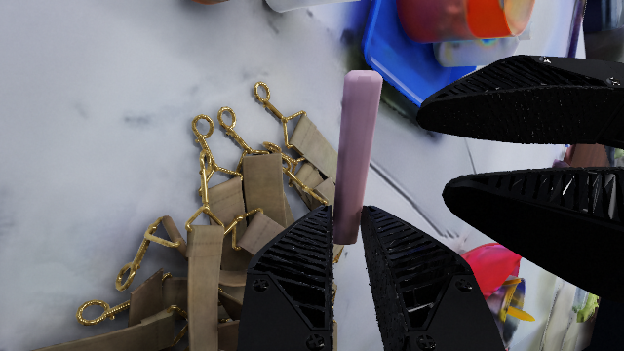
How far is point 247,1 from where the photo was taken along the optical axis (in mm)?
306

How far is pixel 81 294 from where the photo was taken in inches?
9.79

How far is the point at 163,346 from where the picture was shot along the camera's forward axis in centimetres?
27.1

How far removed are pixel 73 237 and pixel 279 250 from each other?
18.2 centimetres

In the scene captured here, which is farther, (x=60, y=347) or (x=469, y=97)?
(x=60, y=347)

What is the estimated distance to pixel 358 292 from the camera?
0.510m

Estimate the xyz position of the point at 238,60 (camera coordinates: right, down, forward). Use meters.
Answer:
(-0.061, -0.094, 0.309)

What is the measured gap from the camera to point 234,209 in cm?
32.2

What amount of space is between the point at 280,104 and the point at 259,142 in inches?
1.65

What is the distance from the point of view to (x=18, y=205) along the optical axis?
21.5 centimetres

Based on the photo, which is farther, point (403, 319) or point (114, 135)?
point (114, 135)

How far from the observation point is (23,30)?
205mm

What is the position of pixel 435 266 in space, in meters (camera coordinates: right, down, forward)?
(0.039, 0.029, 0.117)

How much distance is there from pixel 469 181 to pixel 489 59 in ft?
1.564

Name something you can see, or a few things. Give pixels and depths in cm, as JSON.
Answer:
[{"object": "pink stick", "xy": [359, 137], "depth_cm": 13.0}, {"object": "brown strap", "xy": [204, 242], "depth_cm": 26.6}]

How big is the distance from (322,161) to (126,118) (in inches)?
7.82

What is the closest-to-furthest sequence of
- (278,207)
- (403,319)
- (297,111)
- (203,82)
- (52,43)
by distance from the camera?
1. (403,319)
2. (52,43)
3. (203,82)
4. (278,207)
5. (297,111)

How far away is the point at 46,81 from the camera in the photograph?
21.6 centimetres
